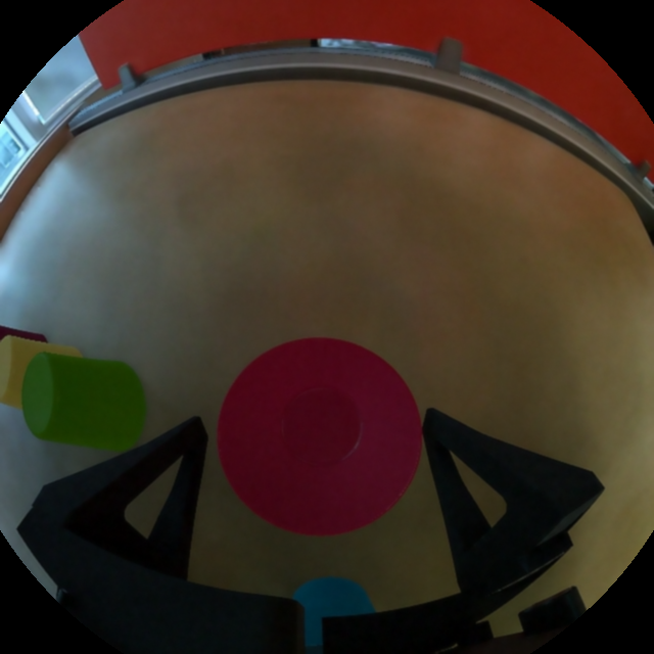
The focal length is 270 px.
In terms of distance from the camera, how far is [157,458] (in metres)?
0.067

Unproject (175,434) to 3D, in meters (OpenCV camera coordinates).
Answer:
(-0.056, 0.039, 0.081)

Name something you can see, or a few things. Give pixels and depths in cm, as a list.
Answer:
- green cup (58, 385): 9.4 cm
- pink cup (358, 454): 15.4 cm

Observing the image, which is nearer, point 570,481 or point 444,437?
point 570,481

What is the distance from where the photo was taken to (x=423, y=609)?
0.043 meters

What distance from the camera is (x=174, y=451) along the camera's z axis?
0.255 ft

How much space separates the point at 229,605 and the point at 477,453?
0.074 m

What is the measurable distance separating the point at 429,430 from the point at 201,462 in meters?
0.099

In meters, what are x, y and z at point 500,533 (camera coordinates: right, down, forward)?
(0.048, 0.058, 0.046)

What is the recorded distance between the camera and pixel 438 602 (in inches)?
1.73

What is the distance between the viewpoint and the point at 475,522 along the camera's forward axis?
0.228 ft

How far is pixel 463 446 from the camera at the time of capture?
7.3cm

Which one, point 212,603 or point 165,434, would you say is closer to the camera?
point 212,603

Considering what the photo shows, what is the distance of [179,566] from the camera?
59mm

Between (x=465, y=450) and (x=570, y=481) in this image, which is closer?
(x=570, y=481)

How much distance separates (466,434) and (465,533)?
42 mm

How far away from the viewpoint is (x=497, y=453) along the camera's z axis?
5.9cm
